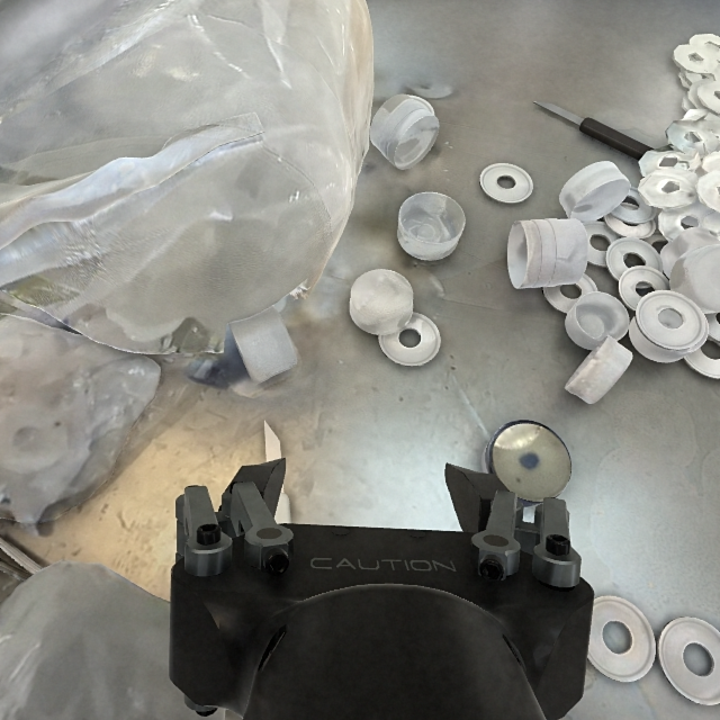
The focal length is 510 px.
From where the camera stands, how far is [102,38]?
1.161 feet

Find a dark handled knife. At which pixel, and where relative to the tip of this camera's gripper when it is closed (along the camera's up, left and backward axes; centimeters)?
(612, 136), offset (28.8, -27.0, -32.5)

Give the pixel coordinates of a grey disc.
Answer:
(531, 469)

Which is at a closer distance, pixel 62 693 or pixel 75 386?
pixel 62 693

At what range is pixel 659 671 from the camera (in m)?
0.346

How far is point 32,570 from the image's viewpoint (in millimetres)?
347

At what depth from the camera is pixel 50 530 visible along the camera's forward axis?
369 mm

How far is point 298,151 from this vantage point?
0.949 feet

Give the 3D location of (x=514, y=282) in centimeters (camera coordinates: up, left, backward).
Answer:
(7.1, -14.3, -47.4)

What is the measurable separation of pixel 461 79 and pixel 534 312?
319mm

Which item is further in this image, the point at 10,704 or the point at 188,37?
the point at 188,37

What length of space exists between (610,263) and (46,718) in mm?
513

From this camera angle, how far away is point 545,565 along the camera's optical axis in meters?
0.111

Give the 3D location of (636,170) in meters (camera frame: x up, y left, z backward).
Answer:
(0.203, -0.295, -0.549)

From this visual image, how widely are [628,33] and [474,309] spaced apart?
0.480 metres

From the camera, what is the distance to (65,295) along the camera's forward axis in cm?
39.4

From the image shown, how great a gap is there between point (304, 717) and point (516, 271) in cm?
46.5

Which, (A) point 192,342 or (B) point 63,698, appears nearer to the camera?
(B) point 63,698

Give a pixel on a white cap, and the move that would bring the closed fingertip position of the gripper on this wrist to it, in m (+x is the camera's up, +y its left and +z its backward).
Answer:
(266, 349), offset (0.055, 0.073, -0.154)

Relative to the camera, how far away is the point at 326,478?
0.393 meters
